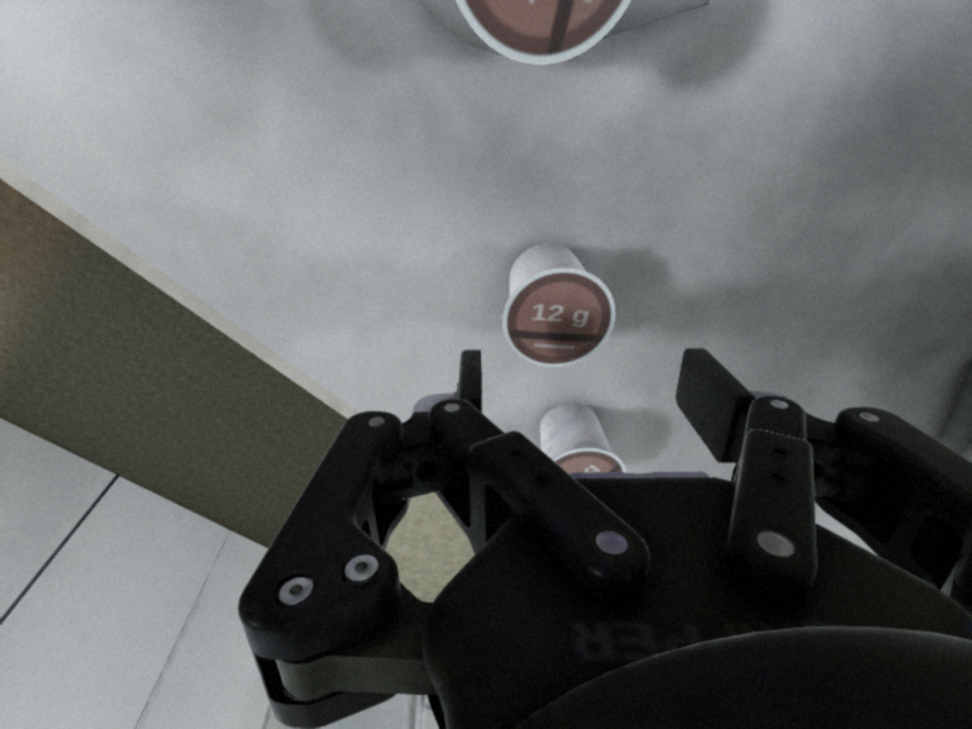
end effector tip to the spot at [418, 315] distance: 11 cm
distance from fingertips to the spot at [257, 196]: 16 cm
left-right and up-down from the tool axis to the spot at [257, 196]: left 14 cm / up 5 cm
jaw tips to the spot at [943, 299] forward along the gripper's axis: 9 cm
